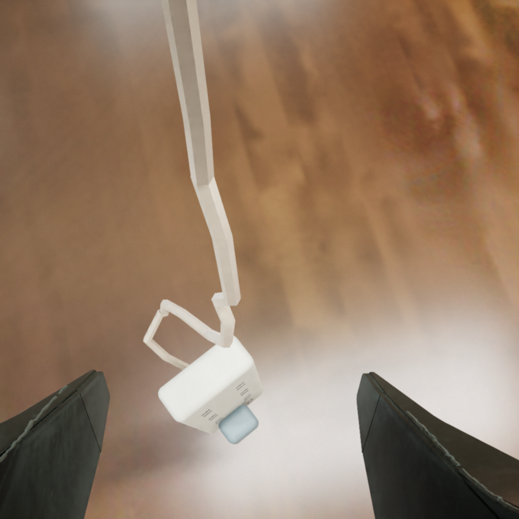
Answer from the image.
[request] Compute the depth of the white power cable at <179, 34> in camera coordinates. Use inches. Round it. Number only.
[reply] 5
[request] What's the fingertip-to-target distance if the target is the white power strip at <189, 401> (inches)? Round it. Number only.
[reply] 12
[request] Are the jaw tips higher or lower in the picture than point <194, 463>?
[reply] Higher
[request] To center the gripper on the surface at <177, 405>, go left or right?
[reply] left
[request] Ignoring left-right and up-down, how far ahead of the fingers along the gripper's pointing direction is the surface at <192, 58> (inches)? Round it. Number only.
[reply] 1
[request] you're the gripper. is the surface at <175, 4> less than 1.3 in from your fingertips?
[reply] No
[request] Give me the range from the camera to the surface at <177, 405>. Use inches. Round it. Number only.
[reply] 17
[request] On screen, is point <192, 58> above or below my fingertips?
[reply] Above
